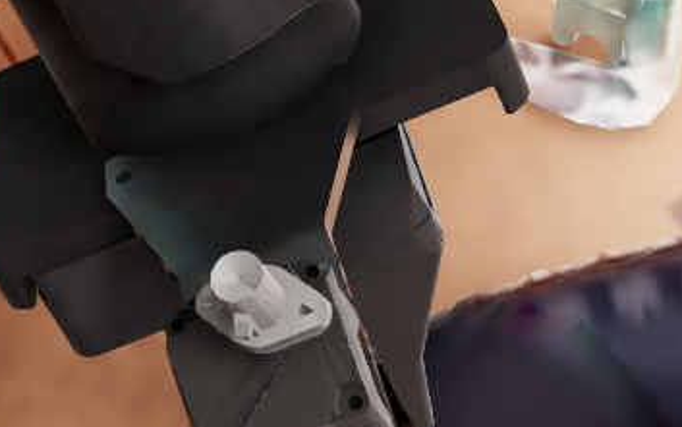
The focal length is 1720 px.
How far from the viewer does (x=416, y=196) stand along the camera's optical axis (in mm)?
307

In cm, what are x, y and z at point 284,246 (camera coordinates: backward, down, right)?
(-26.9, 0.5, -0.9)

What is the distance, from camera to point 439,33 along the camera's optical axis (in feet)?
0.99

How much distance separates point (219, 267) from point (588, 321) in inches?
7.32

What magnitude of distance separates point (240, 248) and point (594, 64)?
0.27 meters

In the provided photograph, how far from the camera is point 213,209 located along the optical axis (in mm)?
282

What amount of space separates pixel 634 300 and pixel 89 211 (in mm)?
152

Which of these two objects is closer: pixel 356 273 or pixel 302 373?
pixel 302 373

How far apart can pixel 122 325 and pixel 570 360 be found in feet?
0.42

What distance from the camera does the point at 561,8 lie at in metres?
0.51

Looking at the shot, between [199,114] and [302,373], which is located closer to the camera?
[302,373]

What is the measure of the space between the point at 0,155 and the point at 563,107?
23.2 cm

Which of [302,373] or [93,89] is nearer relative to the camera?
[302,373]

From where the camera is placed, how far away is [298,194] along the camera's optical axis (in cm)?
27.7

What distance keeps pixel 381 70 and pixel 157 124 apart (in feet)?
0.13

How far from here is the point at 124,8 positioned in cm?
27.2

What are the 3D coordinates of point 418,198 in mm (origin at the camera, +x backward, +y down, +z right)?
(-308, -3, 14)

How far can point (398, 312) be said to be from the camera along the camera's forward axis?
329mm

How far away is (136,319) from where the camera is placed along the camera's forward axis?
12.30 inches

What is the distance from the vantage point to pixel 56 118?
32.9 cm

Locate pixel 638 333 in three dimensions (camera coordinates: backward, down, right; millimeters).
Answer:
(-399, 27, 67)
